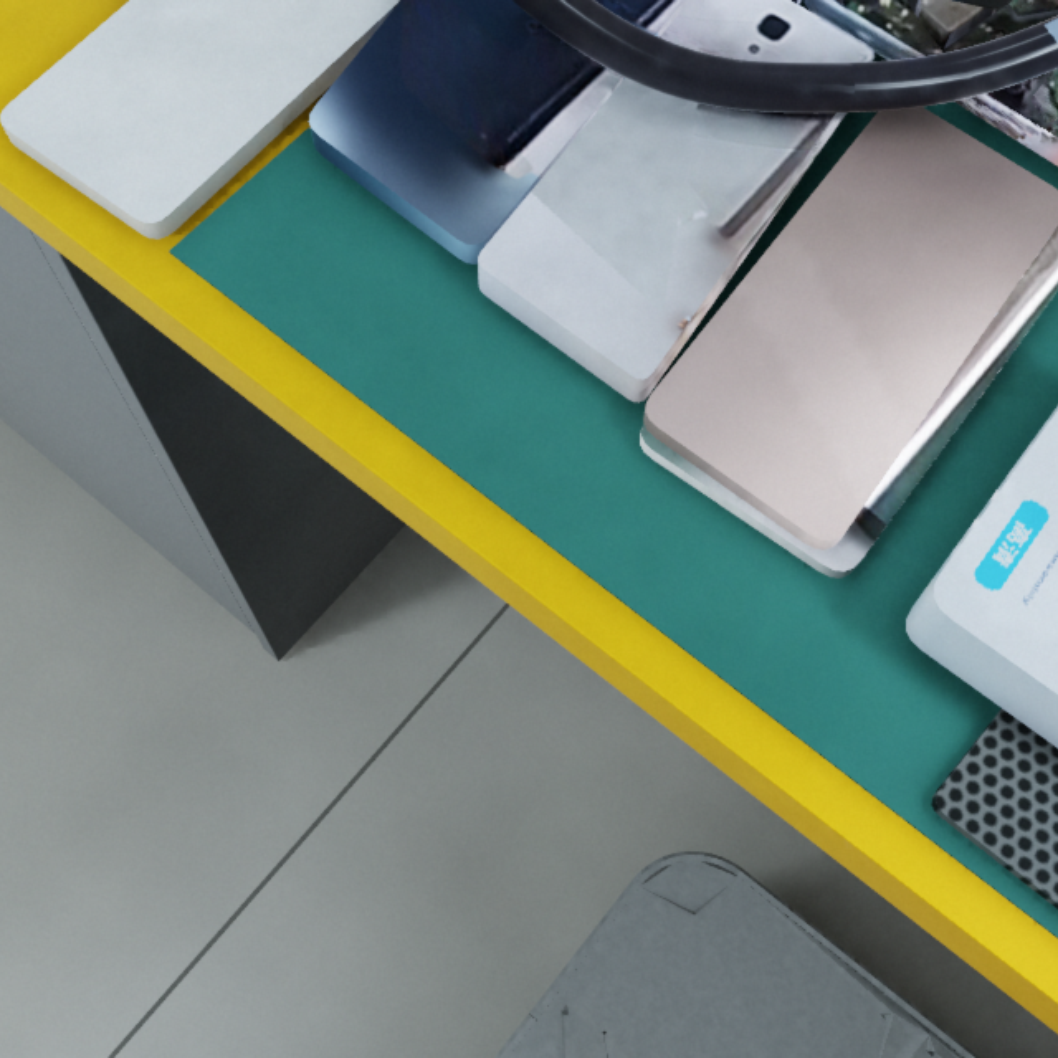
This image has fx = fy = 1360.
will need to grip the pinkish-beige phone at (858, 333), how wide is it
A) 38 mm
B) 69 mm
B
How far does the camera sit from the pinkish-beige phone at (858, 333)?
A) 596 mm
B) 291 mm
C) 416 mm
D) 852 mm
C
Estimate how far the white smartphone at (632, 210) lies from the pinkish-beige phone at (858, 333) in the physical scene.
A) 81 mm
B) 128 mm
A
